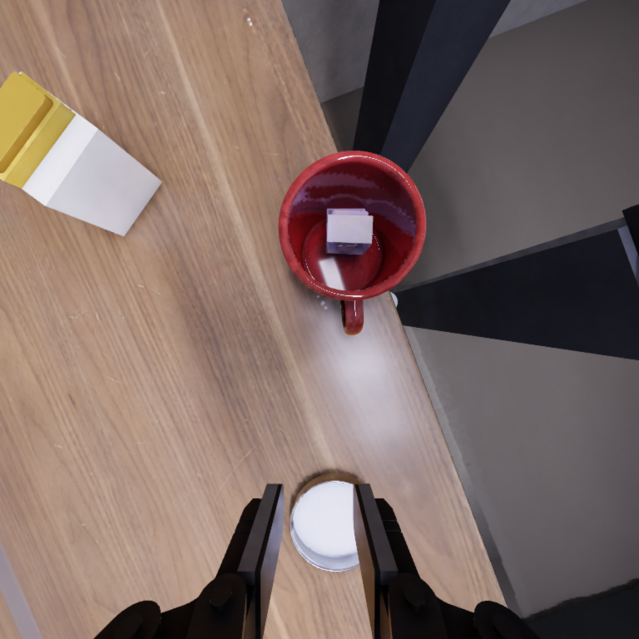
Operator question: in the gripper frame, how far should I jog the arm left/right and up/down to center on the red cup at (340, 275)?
You'd move 2.1 centimetres to the right and 12.0 centimetres up.
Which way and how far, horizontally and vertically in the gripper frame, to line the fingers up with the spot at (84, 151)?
Aligning the claw with the spot at (84, 151) in the gripper's frame takes 16.3 centimetres to the left and 19.7 centimetres up.
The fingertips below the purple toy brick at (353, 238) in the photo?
Yes.
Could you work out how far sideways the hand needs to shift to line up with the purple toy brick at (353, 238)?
Roughly 2.4 centimetres to the right.
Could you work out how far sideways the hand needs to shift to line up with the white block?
Roughly 16.7 centimetres to the left.
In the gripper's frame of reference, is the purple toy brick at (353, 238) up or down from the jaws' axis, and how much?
The up/down move of the end effector in its own frame that lines it up with the purple toy brick at (353, 238) is 13.7 centimetres up.
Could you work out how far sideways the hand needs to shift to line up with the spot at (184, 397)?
Roughly 13.4 centimetres to the left.
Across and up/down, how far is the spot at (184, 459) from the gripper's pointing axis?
The in-plane displacement from the gripper axis to the spot at (184, 459) amounts to 13.5 centimetres to the left and 6.1 centimetres down.
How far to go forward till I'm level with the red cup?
The red cup: 12.6 centimetres.
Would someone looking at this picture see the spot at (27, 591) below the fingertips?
Yes.
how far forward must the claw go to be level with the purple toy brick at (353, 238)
I'd say 7.1 centimetres.
